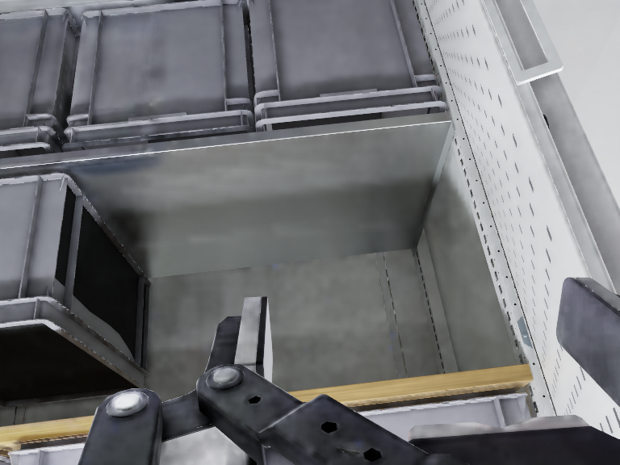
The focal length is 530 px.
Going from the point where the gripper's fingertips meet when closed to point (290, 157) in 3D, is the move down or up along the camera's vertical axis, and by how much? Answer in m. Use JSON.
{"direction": "up", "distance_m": 0.179}

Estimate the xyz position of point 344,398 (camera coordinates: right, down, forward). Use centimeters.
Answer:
(5.3, 25.6, 81.4)

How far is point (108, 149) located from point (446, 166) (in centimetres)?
76.3

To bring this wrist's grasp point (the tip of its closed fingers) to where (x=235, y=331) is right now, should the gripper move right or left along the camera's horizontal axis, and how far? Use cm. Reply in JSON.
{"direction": "left", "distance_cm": 4.9}

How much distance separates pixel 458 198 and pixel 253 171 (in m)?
0.470

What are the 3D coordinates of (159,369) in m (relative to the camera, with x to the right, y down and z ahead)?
(-0.416, 0.378, 1.460)

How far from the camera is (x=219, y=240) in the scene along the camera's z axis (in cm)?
140.4

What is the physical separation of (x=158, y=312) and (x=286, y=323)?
37.5 centimetres

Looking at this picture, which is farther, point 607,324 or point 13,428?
point 13,428

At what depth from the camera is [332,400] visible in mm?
90

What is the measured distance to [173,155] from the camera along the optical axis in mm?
1070

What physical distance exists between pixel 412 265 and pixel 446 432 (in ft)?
4.975

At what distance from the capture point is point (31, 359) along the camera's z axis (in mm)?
1131

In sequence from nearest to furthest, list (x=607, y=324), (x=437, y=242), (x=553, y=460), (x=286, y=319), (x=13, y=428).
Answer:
(x=553, y=460) < (x=607, y=324) < (x=13, y=428) < (x=437, y=242) < (x=286, y=319)

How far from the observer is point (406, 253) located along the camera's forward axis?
1600 millimetres

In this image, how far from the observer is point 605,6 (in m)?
1.151

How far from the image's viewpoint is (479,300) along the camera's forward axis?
1141 mm

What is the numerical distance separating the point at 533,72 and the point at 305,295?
1.326m

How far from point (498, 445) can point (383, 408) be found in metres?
0.768

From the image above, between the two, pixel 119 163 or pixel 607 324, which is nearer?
pixel 607 324

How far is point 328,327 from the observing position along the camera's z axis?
1503 millimetres

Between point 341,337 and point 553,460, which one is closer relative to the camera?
point 553,460

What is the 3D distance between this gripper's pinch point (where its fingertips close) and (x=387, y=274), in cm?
142.6

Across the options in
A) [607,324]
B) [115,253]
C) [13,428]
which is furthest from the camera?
[115,253]

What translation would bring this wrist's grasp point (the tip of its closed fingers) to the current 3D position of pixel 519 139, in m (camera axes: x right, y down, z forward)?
(0.111, -0.083, 0.188)

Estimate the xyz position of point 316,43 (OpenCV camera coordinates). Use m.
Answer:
(0.016, -0.427, 1.198)

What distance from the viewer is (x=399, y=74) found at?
1.146 m
